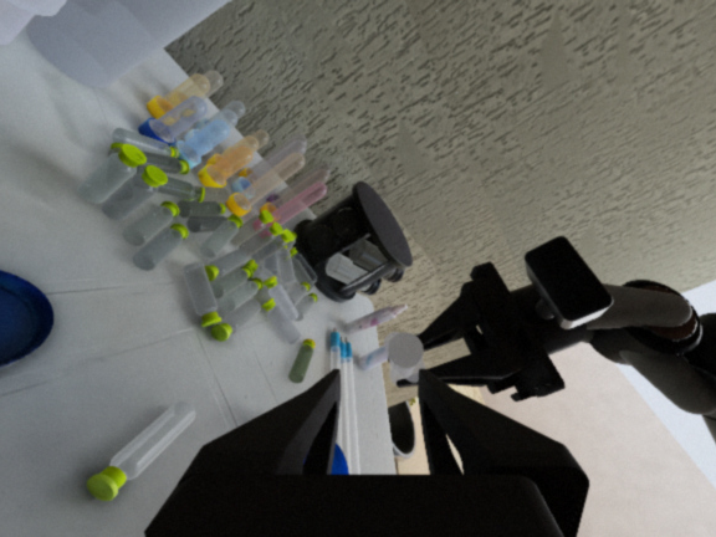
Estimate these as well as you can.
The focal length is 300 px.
1. Say the depth of the short tube seen at (x=228, y=167). Use cm.
39.9 cm
2. Say the depth of the tall tube seen at (x=287, y=168). Use cm.
40.0 cm
3. Say the depth of the spot at pixel (x=620, y=106). Use cm.
58.5 cm
4. Say the depth of the upturned clear tube seen at (x=192, y=110). Use cm.
34.7 cm
5. Say the depth of the spot at pixel (x=494, y=316). Use cm.
21.1 cm
6. Say the depth of the black round rack seen at (x=363, y=203). Use cm.
48.9 cm
7. Do you think the spot at pixel (x=3, y=88) or the spot at pixel (x=385, y=228) is closer to the camera?
the spot at pixel (x=3, y=88)
